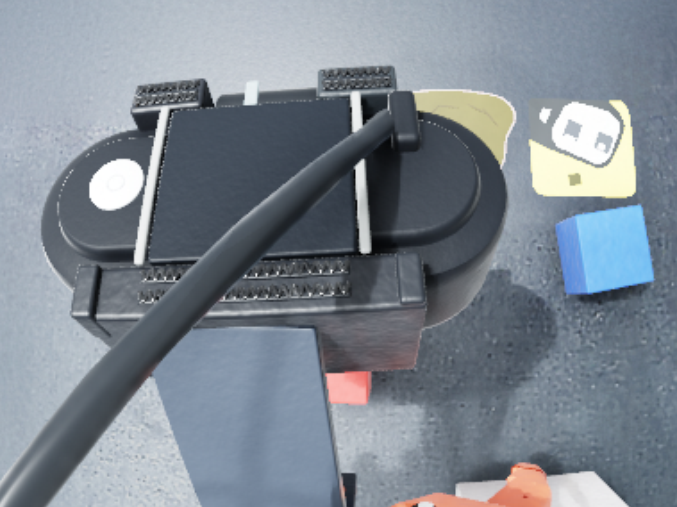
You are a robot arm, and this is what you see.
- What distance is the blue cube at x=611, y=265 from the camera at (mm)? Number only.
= 200
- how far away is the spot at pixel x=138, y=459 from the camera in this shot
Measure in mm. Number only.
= 242
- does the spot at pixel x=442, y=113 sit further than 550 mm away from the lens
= no
